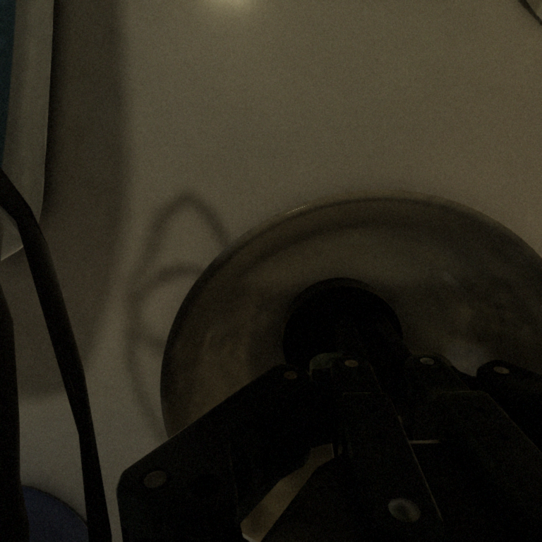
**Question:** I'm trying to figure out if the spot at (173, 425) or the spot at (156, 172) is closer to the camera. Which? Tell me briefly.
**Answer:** The spot at (173, 425), I think.

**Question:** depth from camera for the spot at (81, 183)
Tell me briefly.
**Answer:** Estimated at 17.2 centimeters.

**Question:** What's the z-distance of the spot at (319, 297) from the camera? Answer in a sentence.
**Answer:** It's roughly 16.4 centimeters from the lens.

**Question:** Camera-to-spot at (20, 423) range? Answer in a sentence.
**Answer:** The camera is 20.4 centimeters from the spot at (20, 423).

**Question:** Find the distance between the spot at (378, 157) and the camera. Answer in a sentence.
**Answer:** That's 16.7 centimeters.

